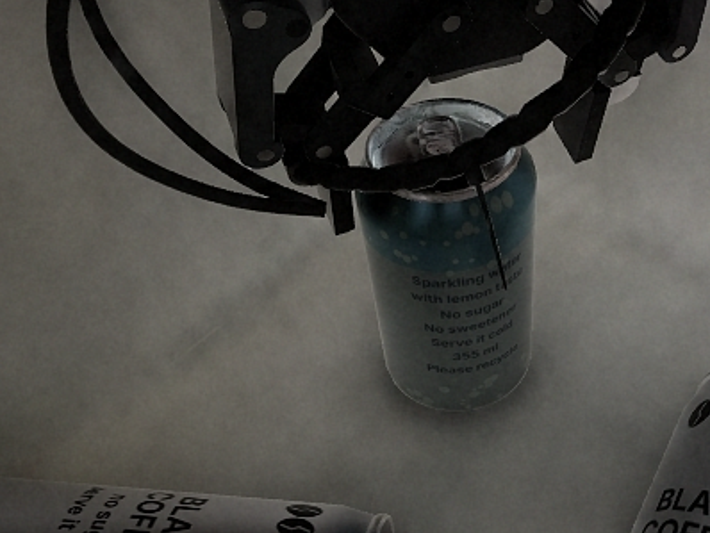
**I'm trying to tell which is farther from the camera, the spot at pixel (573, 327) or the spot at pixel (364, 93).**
The spot at pixel (573, 327) is the more distant one.

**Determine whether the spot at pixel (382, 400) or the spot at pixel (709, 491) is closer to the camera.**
The spot at pixel (709, 491) is closest.

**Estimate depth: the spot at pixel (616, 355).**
Maybe 36.2 cm.

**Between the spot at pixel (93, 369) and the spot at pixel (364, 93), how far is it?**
~20.9 cm

